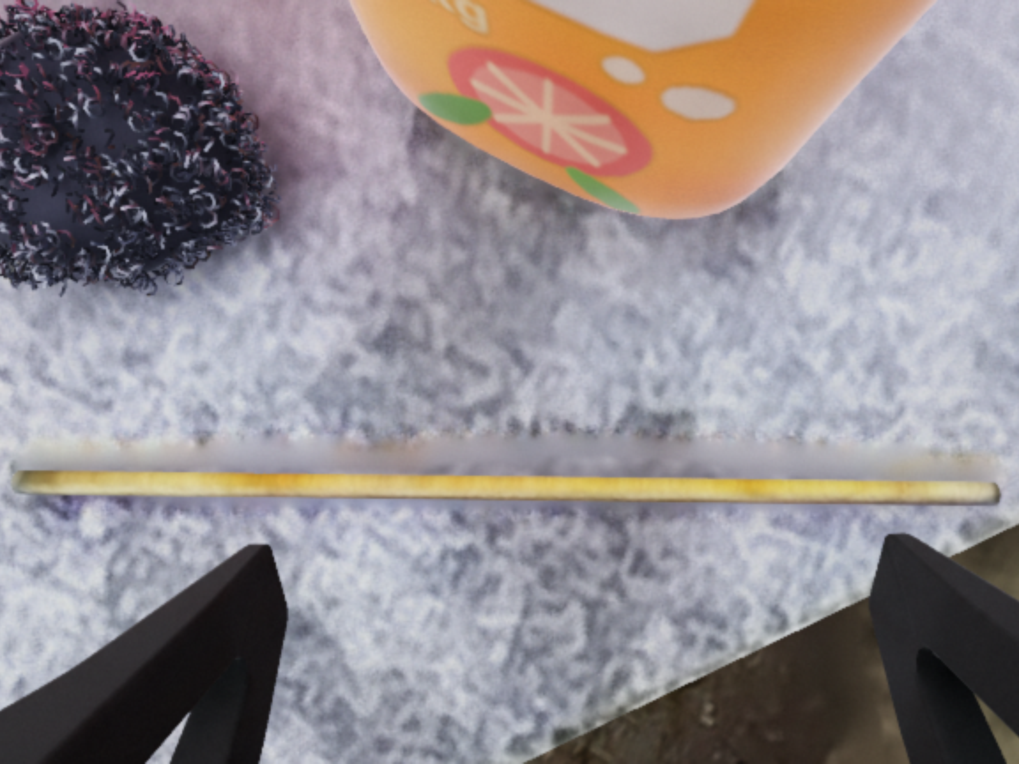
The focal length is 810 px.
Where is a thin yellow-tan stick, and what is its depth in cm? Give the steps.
Pixel: (351, 481)
Endpoints: (11, 482), (1001, 494)
Size in pixels = √((1001 − 11)² + (494 − 482)²) = 990 px
Real size ≈ 23.6 cm
Distance = focal length × real size / size in pixels = 810 × 23.6 / 990 = 19.3 cm
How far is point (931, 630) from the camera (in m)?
0.10
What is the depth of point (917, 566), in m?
0.10
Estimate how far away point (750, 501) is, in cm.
19.3
